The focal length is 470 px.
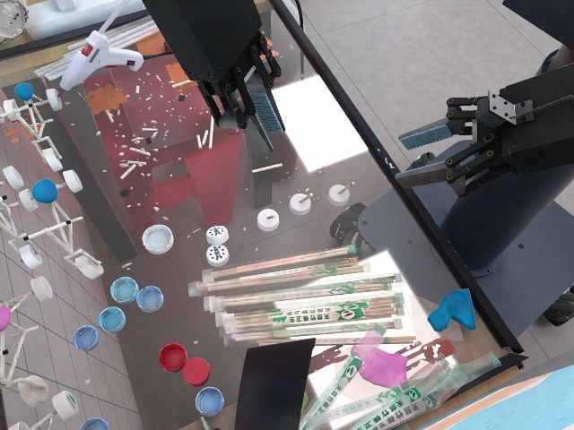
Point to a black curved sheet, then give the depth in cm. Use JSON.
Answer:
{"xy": [282, 395], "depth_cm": 51.6}

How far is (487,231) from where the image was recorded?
1.01 metres

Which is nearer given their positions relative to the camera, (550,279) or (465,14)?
(550,279)

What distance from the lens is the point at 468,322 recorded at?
0.57m

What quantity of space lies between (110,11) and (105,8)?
0.41 inches

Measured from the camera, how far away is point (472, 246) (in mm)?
1078

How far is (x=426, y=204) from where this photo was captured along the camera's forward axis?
4.190ft

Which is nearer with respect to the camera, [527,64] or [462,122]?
[462,122]

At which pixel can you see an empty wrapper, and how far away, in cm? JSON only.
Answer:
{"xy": [360, 408], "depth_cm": 52.2}

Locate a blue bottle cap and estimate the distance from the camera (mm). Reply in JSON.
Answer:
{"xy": [214, 399], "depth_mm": 541}

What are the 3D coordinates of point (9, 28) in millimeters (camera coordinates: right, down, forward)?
(-431, -290, 731)

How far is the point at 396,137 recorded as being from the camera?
173.7 cm

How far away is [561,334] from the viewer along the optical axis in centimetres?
138.5

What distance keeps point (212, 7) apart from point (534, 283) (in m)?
1.07

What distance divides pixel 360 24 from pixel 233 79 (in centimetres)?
174.8

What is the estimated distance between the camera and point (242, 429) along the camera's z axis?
0.51m

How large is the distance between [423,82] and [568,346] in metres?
1.07

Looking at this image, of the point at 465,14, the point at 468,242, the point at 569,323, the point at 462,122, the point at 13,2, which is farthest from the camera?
the point at 465,14

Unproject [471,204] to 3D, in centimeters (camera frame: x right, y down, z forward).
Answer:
(39.1, -2.2, 99.9)

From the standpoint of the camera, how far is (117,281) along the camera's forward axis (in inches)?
23.62

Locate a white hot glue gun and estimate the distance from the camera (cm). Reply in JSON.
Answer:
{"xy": [80, 66], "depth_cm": 71.6}

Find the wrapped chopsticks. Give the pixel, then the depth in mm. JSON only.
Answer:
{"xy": [297, 256], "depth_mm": 625}
